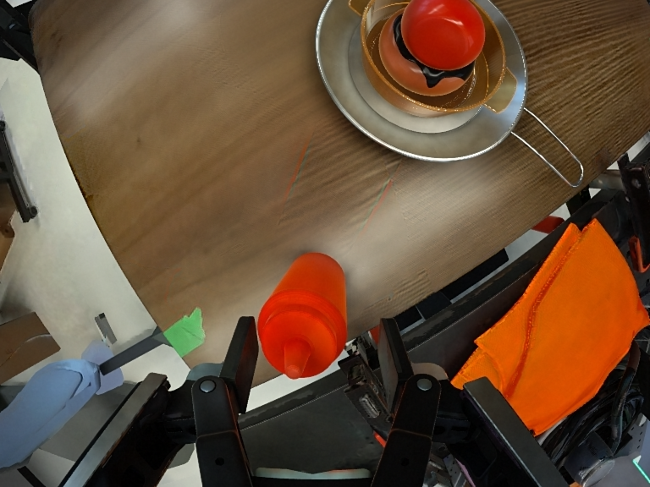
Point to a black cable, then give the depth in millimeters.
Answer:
[636,357], 162 millimeters

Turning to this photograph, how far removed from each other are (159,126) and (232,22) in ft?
0.288

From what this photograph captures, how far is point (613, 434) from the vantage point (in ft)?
0.531

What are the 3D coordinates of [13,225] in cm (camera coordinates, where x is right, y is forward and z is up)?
(-141.6, 91.2, 8.3)

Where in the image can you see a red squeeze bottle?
[324,285]

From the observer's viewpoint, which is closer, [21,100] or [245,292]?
[245,292]

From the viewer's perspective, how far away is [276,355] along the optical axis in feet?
0.352

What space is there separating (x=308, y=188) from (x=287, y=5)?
130 millimetres

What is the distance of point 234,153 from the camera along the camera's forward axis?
7.38 inches

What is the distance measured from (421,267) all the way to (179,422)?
0.552 ft

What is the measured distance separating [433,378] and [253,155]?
0.160 m

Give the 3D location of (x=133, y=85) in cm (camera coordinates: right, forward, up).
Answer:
(-13.9, 17.7, 11.5)

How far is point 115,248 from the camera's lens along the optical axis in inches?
7.87

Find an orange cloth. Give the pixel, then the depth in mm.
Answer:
(592, 289), 170 mm

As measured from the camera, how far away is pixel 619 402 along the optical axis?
15.3 cm

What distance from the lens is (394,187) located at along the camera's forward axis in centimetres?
19.1

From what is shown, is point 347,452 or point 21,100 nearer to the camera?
point 347,452

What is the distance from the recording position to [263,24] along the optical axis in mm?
171

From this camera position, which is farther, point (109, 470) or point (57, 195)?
point (57, 195)

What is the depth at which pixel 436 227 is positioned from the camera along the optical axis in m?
0.195
